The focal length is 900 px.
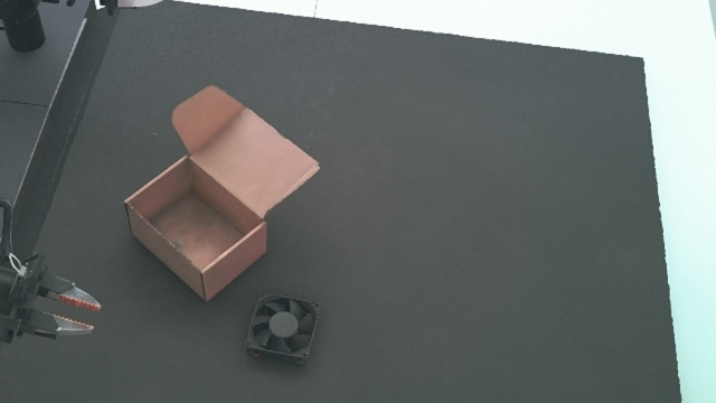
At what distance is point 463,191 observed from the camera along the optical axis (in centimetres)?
149.3

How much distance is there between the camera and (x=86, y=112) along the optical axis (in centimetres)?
152.6

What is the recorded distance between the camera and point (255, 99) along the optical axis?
1.573 metres

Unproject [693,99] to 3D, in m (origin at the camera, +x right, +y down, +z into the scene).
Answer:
(0.623, -0.190, 1.673)

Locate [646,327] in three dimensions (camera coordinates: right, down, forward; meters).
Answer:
(0.440, 0.192, 1.373)

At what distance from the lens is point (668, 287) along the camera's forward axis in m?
1.418

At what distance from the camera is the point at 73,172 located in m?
1.453

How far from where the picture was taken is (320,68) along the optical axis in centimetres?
162.6

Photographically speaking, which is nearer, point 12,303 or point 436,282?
point 12,303

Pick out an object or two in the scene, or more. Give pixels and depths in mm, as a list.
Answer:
- cooling fan (297, 334): 1308 mm
- open cardboard box (239, 156): 1378 mm

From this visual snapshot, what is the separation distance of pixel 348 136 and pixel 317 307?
0.351 m

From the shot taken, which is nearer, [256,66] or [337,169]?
[337,169]

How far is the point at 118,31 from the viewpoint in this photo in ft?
5.377

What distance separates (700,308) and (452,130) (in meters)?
0.499

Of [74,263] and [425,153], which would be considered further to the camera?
[425,153]

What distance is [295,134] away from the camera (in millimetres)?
1534

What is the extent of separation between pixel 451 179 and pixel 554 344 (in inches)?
12.88

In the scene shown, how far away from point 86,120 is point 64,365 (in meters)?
0.448
